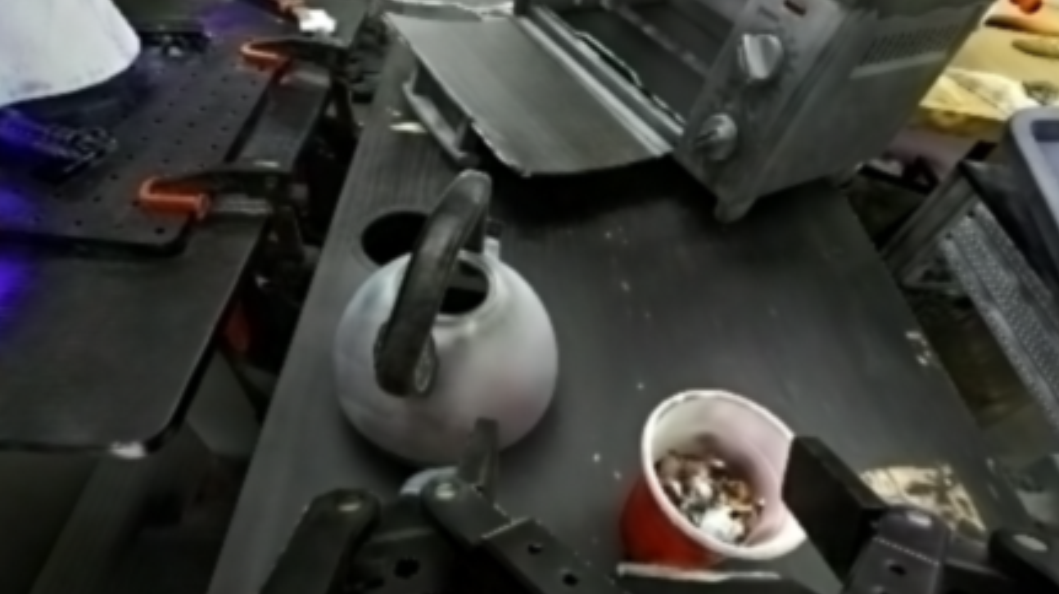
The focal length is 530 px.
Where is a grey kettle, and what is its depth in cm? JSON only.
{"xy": [482, 325], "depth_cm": 26.9}
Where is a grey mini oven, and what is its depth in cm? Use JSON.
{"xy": [814, 92], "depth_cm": 39.5}
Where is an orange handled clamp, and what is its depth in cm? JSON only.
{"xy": [256, 180], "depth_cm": 37.1}
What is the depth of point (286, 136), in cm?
46.4
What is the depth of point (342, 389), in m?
0.29
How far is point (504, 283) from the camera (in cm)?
28.8
